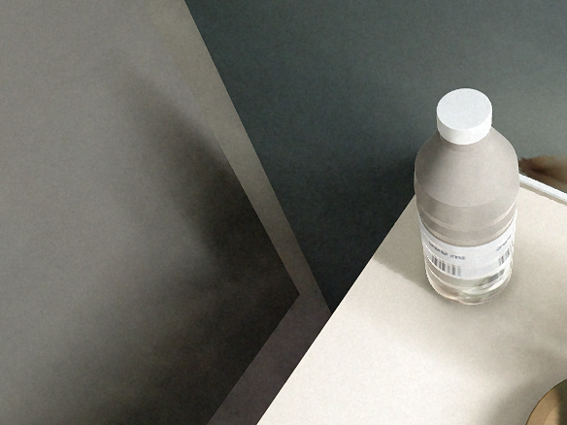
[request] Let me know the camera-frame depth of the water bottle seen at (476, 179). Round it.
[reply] 39 cm
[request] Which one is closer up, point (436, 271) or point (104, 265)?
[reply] point (436, 271)
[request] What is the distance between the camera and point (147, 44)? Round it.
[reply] 78 cm
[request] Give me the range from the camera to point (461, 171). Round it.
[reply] 39 cm
